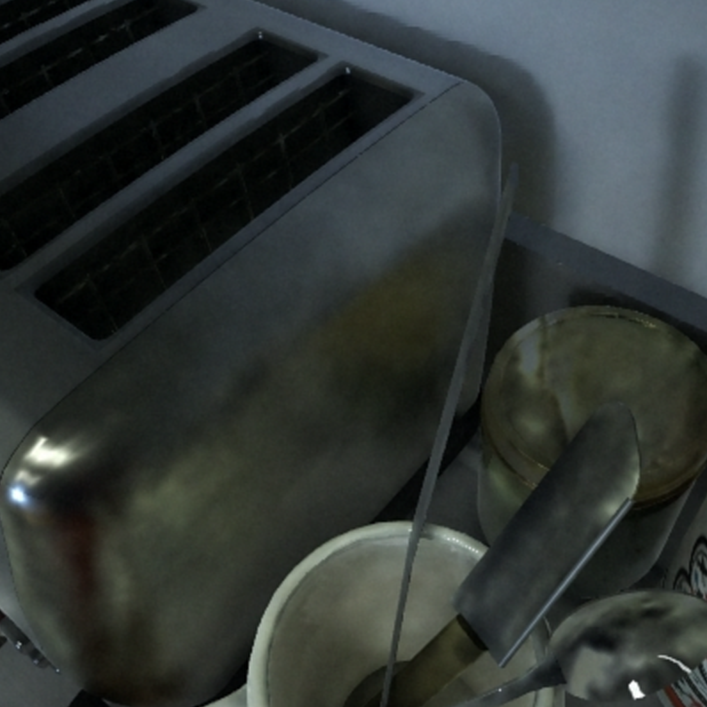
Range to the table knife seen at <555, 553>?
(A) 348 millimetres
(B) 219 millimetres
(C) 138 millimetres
B
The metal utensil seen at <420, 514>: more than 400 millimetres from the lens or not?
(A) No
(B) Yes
A
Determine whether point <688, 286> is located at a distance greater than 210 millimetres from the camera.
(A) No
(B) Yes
B
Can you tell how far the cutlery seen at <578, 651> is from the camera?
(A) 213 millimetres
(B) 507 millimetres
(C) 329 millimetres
A
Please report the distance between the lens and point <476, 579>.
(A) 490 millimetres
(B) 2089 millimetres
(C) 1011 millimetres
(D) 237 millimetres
D
